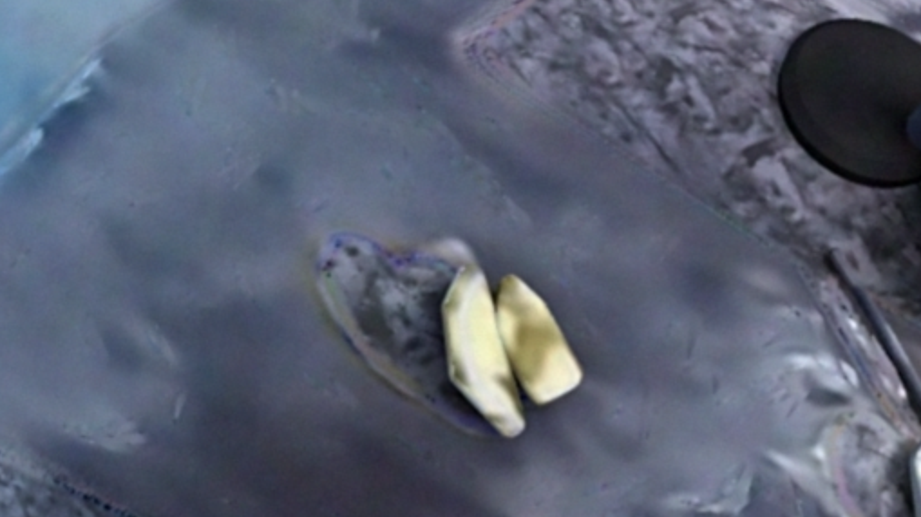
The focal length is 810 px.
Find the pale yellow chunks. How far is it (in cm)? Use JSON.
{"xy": [473, 344], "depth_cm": 20.3}
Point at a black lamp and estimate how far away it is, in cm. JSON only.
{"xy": [914, 114], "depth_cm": 23.2}
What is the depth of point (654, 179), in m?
0.24
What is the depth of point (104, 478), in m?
0.20
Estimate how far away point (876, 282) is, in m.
0.23
